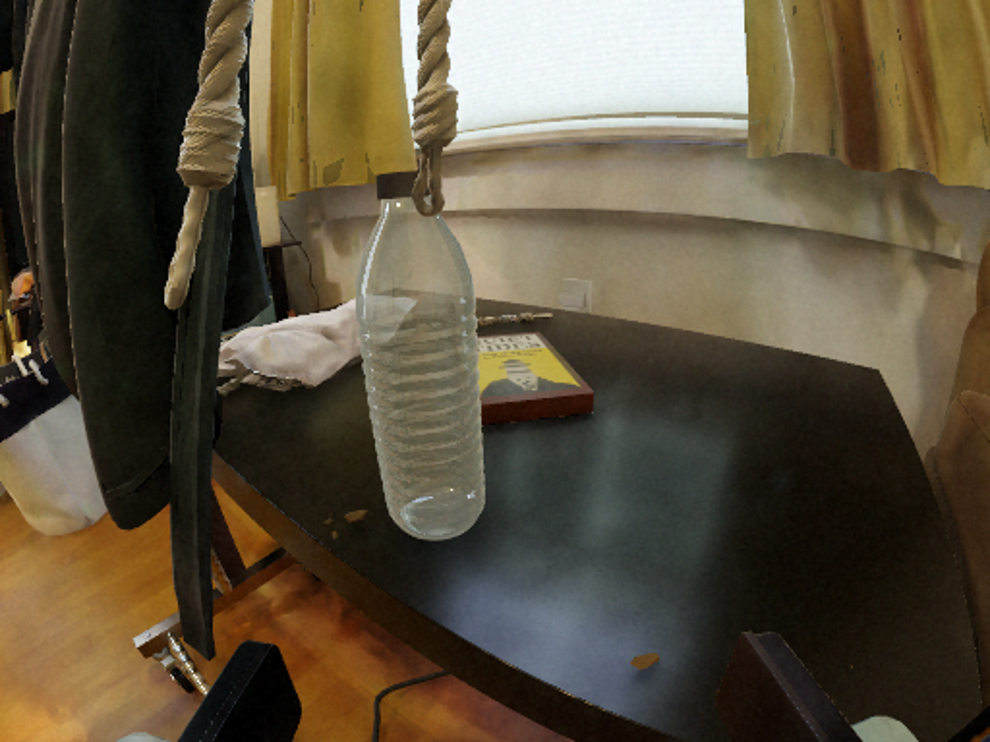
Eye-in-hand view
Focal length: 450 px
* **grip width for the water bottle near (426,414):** 55 millimeters
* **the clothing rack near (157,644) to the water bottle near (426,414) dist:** 655 millimeters
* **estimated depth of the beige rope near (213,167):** 84 millimeters
